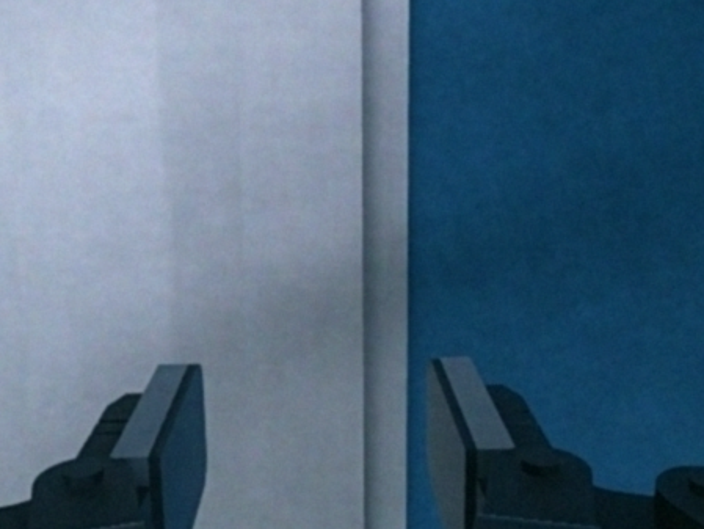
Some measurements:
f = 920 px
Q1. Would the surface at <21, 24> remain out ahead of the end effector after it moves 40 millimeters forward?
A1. Yes.

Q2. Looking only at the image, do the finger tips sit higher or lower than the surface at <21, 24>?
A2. Lower.

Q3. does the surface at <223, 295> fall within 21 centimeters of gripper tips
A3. Yes.

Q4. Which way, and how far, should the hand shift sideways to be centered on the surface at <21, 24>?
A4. Left by 73 millimeters.

